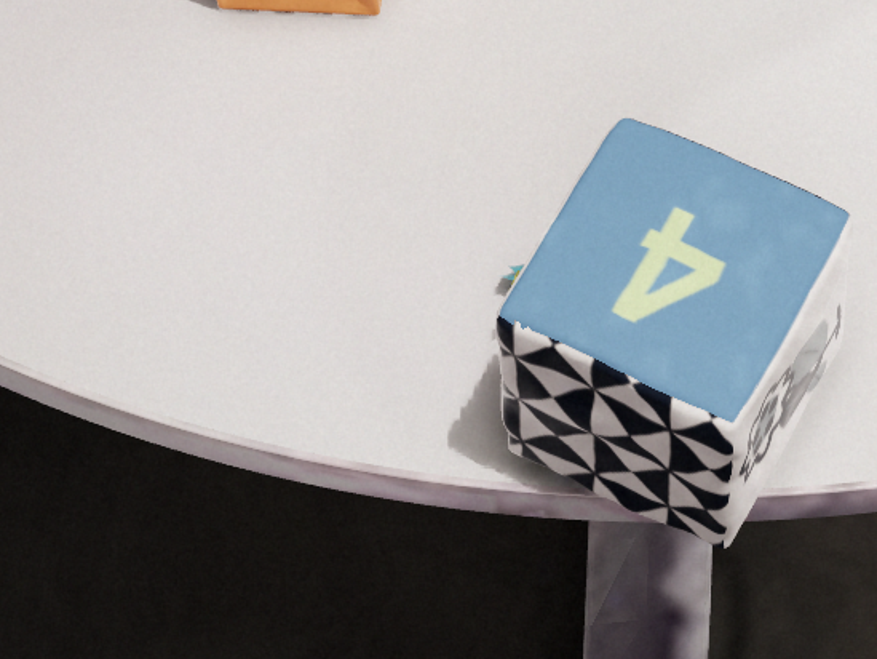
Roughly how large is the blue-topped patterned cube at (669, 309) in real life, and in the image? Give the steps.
Physical size ≈ 10.5 cm
Endpoints: (583, 485), (742, 163)
Size in pixels = √((742 - 583)² + (485 - 163)²) = 359 px
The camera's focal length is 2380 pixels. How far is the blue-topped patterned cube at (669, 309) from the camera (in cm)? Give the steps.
Depth = focal length · physical size / size in pixels = 2380 · 10.5 / 359 = 69.6 cm
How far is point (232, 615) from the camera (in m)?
1.487
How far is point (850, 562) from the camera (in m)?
1.501
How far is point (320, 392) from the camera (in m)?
0.720
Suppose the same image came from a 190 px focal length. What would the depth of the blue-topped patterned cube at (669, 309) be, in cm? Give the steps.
Depth = focal length · physical size / size in pixels = 190 · 10.5 / 359 = 5.6 cm
